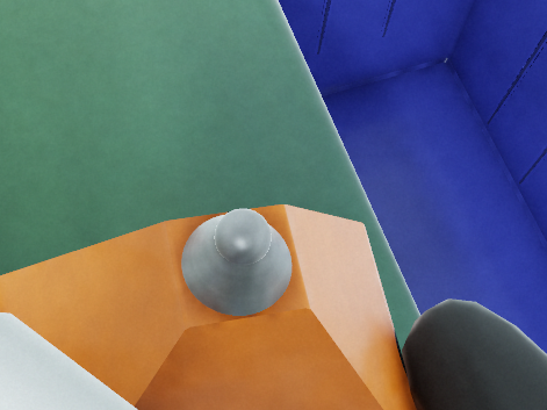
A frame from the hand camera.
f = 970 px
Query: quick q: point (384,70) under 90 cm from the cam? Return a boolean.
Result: true
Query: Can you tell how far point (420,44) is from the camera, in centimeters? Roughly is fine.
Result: It's about 59 cm away.
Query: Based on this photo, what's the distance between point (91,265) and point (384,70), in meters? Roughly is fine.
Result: I get 0.52 m.
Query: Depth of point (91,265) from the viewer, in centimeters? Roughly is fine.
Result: Looks like 9 cm.
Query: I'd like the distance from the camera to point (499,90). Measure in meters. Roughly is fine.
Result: Estimated at 0.57 m.
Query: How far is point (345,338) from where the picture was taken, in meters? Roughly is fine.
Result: Maybe 0.09 m.
